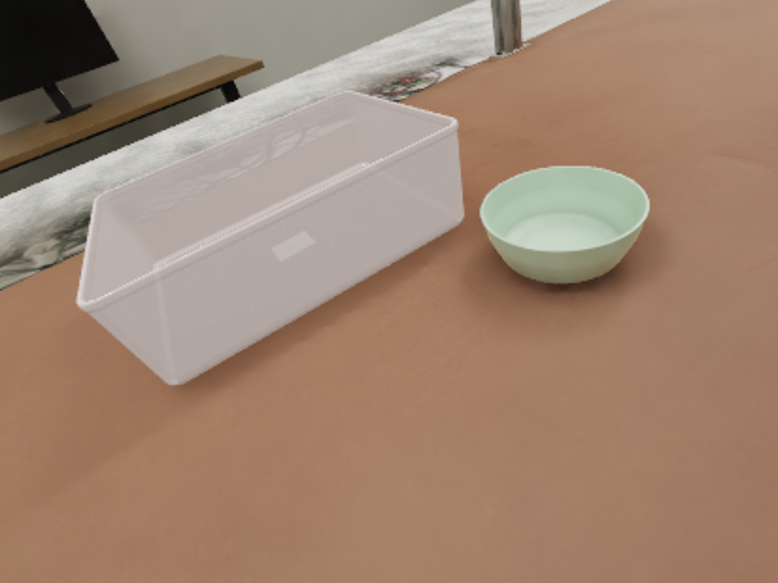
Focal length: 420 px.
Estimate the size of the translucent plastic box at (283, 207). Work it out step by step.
True size ~ 32.2 cm
Edge pixels: (93, 316), (445, 115)
Size in the image = sqrt((445 - 93)**2 + (316 - 115)**2) = 405 px
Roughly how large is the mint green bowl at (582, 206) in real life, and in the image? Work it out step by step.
True size ~ 11.4 cm
Edge pixels: (483, 224), (643, 224)
Size in the image = 643 - 483 = 160 px
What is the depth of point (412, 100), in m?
0.777
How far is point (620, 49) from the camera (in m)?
0.708
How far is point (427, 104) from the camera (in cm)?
73.8
